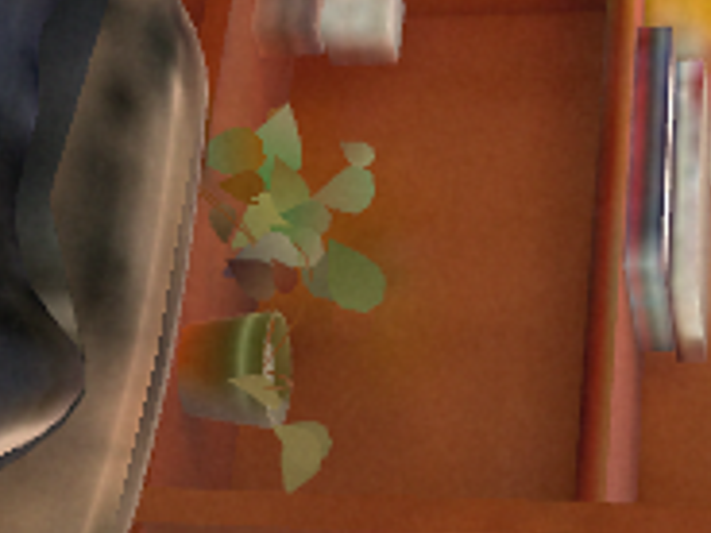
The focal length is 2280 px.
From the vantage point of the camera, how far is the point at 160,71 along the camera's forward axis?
1037mm

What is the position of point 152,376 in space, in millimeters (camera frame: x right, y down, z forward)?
(-87, 47, 979)

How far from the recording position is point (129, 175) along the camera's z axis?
1.02 meters

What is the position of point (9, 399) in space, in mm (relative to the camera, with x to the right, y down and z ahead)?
(-126, 49, 824)

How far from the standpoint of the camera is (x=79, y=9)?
3.107 feet

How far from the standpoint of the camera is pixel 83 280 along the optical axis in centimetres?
99.3

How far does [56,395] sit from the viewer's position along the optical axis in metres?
0.84

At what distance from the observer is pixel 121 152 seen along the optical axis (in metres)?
1.02

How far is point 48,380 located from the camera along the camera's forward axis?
835mm

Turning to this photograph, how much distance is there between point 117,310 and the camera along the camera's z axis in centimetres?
98.9

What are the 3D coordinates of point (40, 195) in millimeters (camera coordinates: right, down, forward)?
(-125, -28, 900)

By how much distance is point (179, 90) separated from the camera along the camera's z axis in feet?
3.40
